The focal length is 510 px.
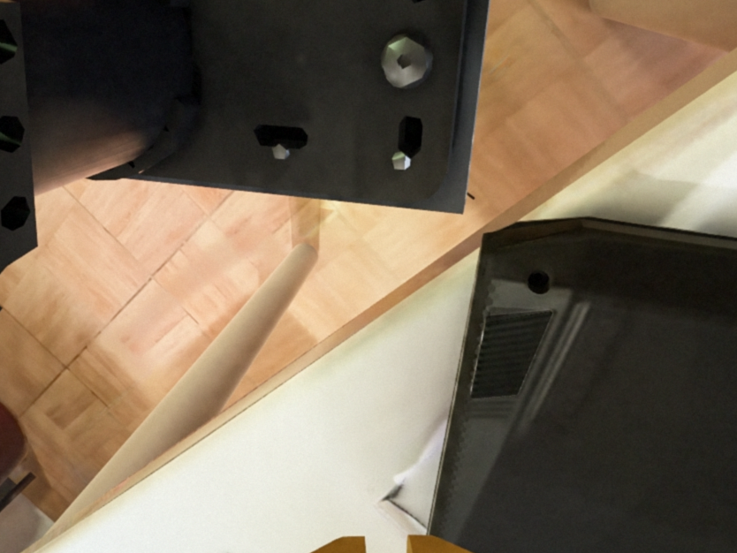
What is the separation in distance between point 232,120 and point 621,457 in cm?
14.7

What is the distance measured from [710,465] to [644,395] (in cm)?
2.9

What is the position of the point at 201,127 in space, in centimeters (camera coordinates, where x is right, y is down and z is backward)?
(-4.6, -4.2, -13.9)

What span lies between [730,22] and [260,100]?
0.268 meters

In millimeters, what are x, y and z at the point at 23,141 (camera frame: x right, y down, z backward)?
(-53, -21, -76)

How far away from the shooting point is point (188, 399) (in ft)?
1.908

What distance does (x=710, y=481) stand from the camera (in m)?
0.150

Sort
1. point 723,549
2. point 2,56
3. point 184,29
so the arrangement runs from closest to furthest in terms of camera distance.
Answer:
point 2,56
point 184,29
point 723,549

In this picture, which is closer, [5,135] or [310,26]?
[5,135]

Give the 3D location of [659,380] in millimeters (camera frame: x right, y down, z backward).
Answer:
(78, 28, -141)

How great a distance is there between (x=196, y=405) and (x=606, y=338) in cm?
53.0

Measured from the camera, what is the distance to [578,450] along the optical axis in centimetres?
15.6

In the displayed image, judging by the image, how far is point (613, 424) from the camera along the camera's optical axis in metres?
0.150

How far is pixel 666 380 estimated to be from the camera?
140 mm

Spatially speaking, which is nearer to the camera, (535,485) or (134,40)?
(134,40)

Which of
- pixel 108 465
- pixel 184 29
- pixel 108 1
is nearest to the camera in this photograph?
pixel 108 1

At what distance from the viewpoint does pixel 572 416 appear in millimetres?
152

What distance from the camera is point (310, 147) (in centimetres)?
13.5

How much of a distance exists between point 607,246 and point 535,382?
0.044 meters

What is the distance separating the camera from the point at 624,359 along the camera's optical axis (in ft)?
0.462

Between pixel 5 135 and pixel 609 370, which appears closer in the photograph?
pixel 5 135

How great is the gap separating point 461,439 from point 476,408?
0.014 m

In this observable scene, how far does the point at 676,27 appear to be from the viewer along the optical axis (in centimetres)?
36.3
